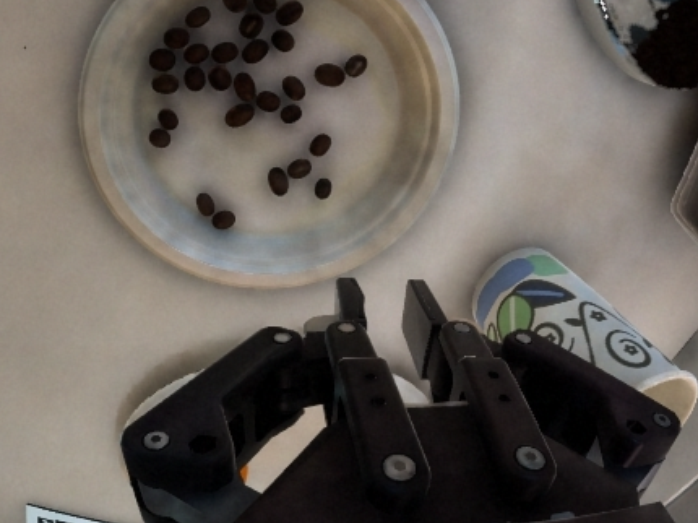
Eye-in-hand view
How do I reposition the tool tip sideways and up or down so it's aimed at pixel (607, 247)? Reply in plain English.
Answer:
I'd say 16 cm right and 0 cm up.
Work out how the tool tip must move in its own frame to touch pixel (555, 311). Reply in plain English.
Answer:
About 8 cm right, 1 cm down and 1 cm forward.
What's the distance from the claw tips to pixel (41, 285)? Reply in plain English.
Answer:
17 cm, roughly.
Distance from the jaw tips to pixel (607, 247) along the approach axis? Reply in plain English.
Answer:
7 cm along the approach axis.
